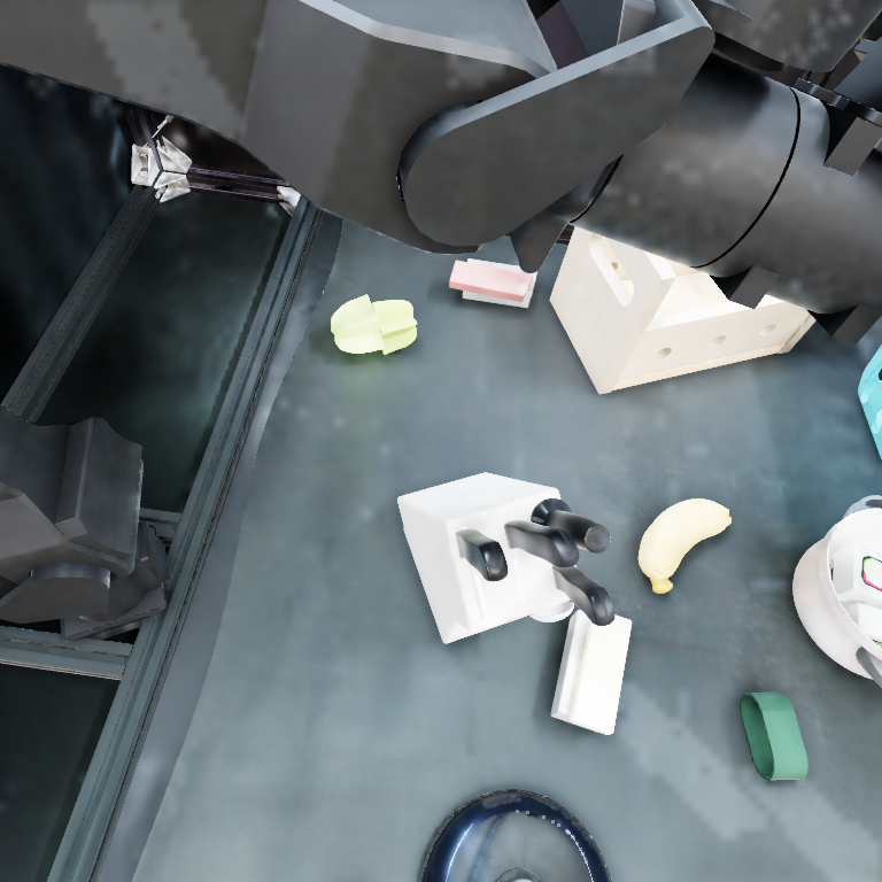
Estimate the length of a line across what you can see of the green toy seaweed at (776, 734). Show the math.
True span ~ 3.5 cm
Edge pixels: (747, 742), (799, 729)
Span in the image = sqrt((799 - 747)**2 + (742 - 729)**2) = 54 px
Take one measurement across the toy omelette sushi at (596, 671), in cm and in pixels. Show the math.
True span ~ 4.1 cm
Edge pixels: (560, 664), (622, 677)
Span in the image = sqrt((622 - 560)**2 + (677 - 664)**2) = 63 px
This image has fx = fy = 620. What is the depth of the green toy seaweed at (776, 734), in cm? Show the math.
Distance from the camera = focal length * true span / span in the image = 620 * 3.5 / 54 = 40.2 cm
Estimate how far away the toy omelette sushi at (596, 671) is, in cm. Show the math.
Distance from the camera = focal length * true span / span in the image = 620 * 4.1 / 63 = 40.3 cm
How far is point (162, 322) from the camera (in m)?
0.56
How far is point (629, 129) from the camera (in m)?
0.14
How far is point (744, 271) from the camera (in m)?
0.20
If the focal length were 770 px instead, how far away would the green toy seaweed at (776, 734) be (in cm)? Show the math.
Distance from the camera = focal length * true span / span in the image = 770 * 3.5 / 54 = 49.9 cm
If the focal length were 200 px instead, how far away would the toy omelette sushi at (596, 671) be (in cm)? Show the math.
Distance from the camera = focal length * true span / span in the image = 200 * 4.1 / 63 = 13.0 cm
